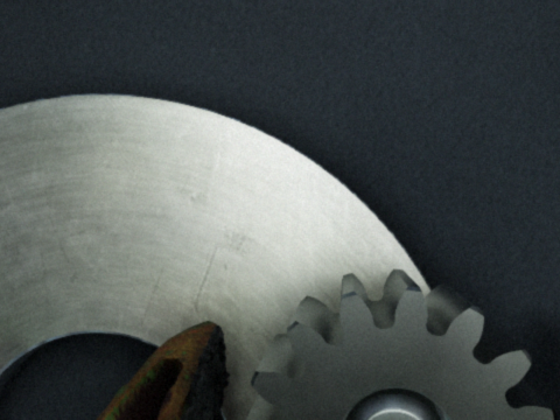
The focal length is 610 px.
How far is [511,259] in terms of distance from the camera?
112 mm

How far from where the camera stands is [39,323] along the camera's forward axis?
0.113 m

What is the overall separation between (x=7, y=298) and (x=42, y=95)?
4.0cm

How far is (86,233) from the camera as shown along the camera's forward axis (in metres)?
0.112

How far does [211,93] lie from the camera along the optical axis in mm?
118

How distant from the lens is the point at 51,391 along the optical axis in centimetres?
12.1

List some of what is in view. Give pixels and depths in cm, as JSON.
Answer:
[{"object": "silver gear", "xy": [320, 354], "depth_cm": 8.2}]

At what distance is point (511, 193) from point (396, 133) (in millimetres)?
24

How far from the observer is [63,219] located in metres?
0.113

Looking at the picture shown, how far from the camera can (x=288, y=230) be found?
0.355 feet

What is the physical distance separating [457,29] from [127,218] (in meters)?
0.070

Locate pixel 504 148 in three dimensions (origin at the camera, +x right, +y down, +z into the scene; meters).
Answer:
(0.042, -0.011, 0.112)

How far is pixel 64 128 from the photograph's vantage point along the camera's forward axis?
113 millimetres

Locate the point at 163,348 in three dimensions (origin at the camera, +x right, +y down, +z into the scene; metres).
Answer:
(-0.017, 0.020, 0.091)

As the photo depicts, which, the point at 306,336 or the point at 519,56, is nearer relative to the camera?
the point at 306,336

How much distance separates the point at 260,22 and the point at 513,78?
0.160ft

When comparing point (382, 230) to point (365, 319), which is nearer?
point (365, 319)
